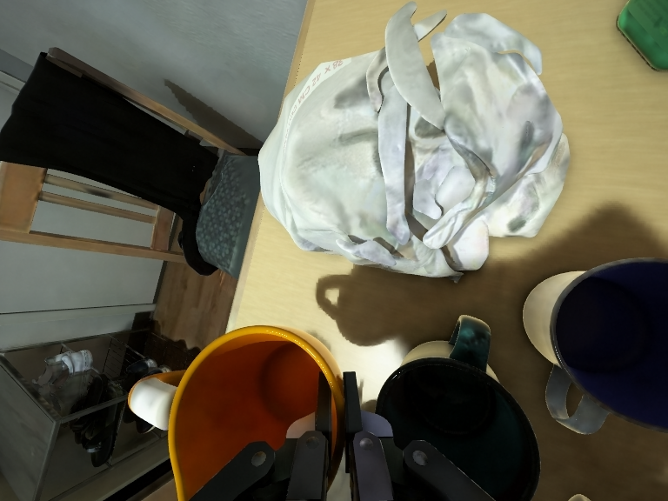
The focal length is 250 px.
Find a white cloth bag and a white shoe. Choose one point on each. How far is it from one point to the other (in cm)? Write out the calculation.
White cloth bag: at (456, 140), depth: about 15.7 cm
White shoe: at (76, 364), depth: about 105.8 cm
Difference across the image: about 128.5 cm
Depth difference = 105.8 - 15.7 = 90.1 cm
Distance = sqrt(difference across the image^2 + depth difference^2) = sqrt(128.5^2 + 90.1^2) = 156.9 cm
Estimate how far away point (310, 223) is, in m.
0.196
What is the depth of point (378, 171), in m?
0.200
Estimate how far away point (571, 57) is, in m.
0.249
